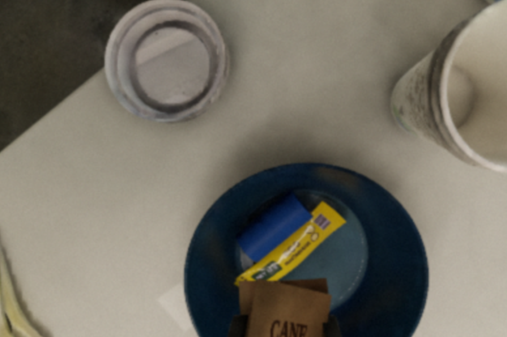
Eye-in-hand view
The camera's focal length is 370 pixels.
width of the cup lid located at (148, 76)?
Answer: I'd say 3.7 inches.
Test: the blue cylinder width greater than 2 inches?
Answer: no
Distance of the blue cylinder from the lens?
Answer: 11.6 inches from the camera.
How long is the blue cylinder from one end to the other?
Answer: around 2.4 inches
